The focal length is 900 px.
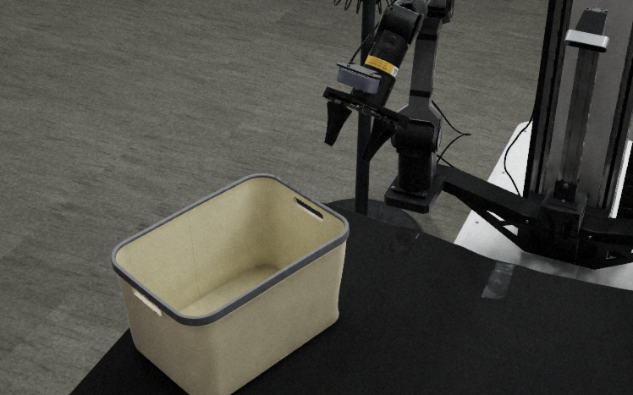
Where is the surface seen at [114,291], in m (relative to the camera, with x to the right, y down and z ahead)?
(-0.621, 0.290, 2.805)

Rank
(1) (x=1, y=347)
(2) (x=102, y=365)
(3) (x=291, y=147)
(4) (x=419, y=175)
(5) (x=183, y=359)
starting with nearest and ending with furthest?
(5) (x=183, y=359)
(2) (x=102, y=365)
(4) (x=419, y=175)
(1) (x=1, y=347)
(3) (x=291, y=147)

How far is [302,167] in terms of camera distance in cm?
337.7

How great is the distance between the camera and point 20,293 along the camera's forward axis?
9.184 feet

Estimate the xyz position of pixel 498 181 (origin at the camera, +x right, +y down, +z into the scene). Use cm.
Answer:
(45.7, -4.1, 225.0)

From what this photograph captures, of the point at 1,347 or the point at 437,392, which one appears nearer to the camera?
the point at 437,392

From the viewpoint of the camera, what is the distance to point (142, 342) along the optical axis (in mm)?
1504

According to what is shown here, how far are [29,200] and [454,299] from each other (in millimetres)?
1993

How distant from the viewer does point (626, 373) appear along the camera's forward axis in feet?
4.94

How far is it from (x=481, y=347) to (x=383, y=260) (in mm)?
287

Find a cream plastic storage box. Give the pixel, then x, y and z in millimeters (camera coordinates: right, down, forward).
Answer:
(223, 307), at (-137, 163, 1338)

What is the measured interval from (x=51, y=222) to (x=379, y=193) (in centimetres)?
113.7

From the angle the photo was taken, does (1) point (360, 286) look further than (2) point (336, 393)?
Yes

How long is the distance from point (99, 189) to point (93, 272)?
18.23 inches

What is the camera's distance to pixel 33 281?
2.85 meters

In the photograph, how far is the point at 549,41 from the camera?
1.76 m

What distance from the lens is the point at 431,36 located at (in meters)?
1.76

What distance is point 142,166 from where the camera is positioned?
3377mm
